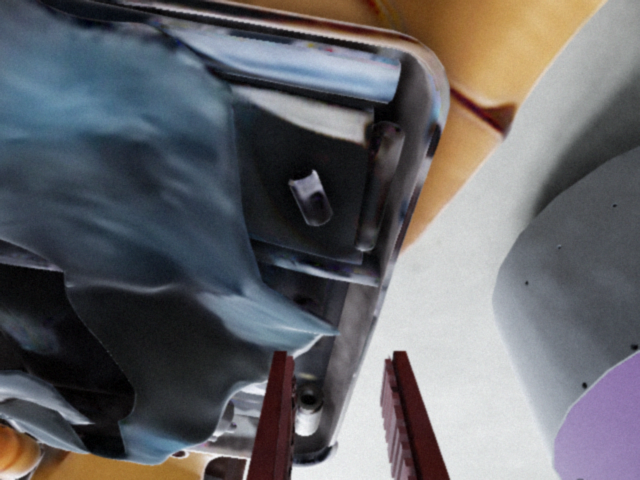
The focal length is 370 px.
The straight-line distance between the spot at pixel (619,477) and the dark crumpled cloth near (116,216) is 679 millimeters.
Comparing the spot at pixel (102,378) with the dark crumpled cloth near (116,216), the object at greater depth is the spot at pixel (102,378).
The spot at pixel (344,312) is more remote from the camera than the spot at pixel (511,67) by 78 millimeters.
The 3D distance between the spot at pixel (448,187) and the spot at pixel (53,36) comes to 164 millimeters.
